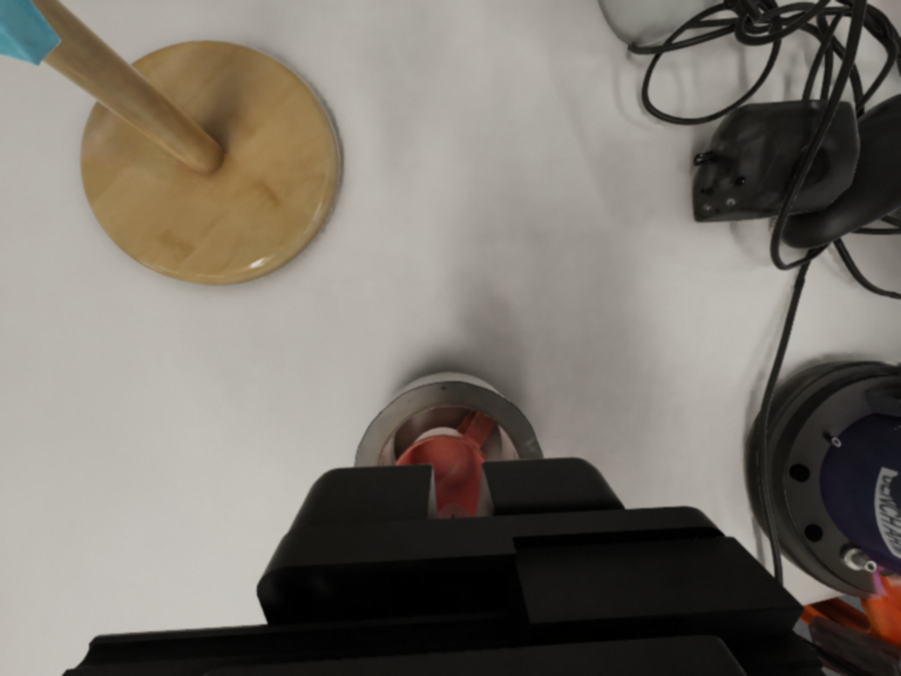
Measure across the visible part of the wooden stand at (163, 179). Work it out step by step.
True span: about 15.2 cm
Edge pixels: (143, 265), (197, 39)
Apparent span = sqrt((197 - 143)^2 + (265 - 39)^2) = 232 px
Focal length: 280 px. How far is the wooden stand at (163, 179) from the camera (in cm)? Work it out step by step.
Distance = focal length * true span / apparent span = 280 * 15.2 / 232 = 18.3 cm
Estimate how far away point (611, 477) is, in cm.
20.0
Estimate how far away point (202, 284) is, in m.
0.19
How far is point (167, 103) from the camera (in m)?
0.15
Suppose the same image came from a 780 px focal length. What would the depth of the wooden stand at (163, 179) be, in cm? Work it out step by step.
Distance = focal length * true span / apparent span = 780 * 15.2 / 232 = 51.1 cm
